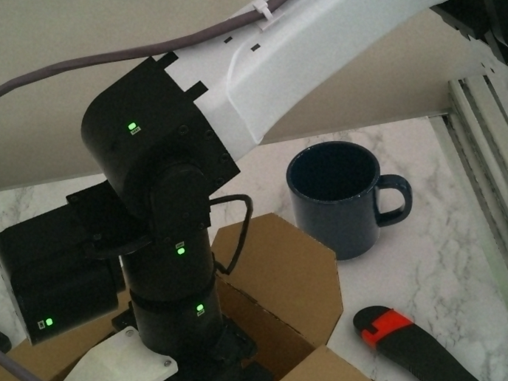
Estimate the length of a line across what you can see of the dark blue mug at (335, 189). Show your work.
Real size: about 10.9 cm
Edge pixels: (295, 156), (380, 227)
Size in the image = sqrt((380 - 295)^2 + (227 - 156)^2) = 111 px
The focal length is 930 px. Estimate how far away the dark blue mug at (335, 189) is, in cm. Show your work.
Depth = focal length * real size / size in the image = 930 * 10.9 / 111 = 91.3 cm
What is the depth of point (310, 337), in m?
0.65
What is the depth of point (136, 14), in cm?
101.2
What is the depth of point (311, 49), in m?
0.53
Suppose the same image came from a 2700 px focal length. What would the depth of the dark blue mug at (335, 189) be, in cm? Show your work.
Depth = focal length * real size / size in the image = 2700 * 10.9 / 111 = 265.1 cm
